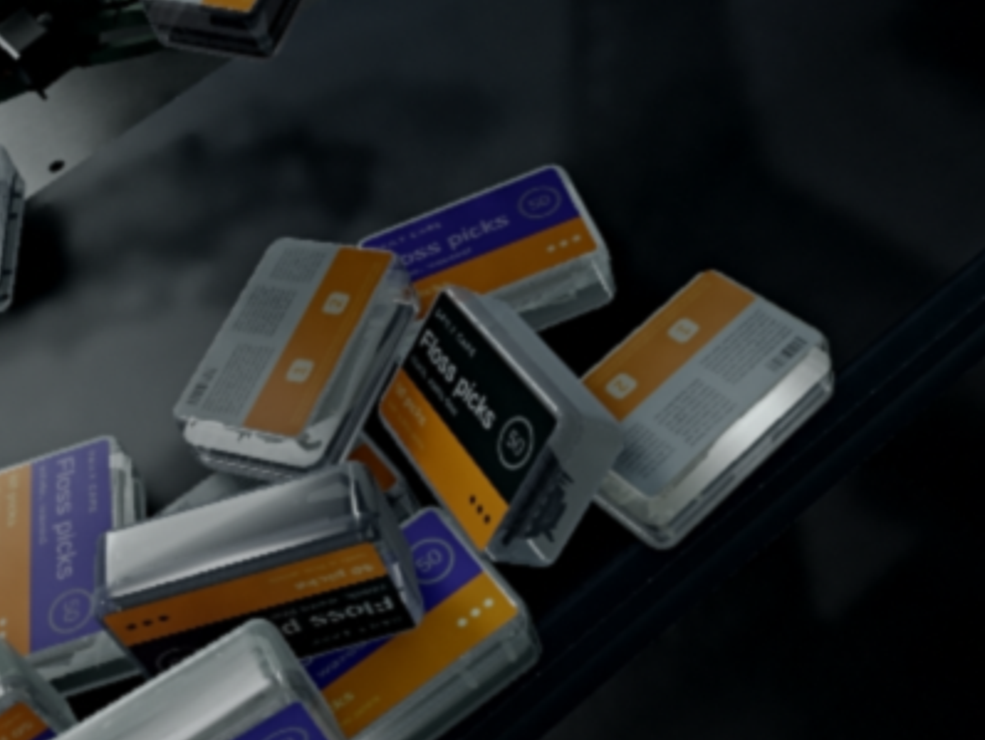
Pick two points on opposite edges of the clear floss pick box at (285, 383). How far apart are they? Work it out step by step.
True span: about 9.0 cm
Endpoints: (240, 474), (353, 247)
Apparent span = sqrt((353 - 240)^2 + (474 - 247)^2) = 254 px
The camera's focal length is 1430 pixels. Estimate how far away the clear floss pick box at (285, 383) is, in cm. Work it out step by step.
Depth = focal length * true span / apparent span = 1430 * 9.0 / 254 = 50.7 cm
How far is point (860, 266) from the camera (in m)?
0.519
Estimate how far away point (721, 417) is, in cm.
45.7
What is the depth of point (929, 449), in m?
1.010
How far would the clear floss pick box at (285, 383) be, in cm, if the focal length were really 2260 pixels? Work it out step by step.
Depth = focal length * true span / apparent span = 2260 * 9.0 / 254 = 80.1 cm
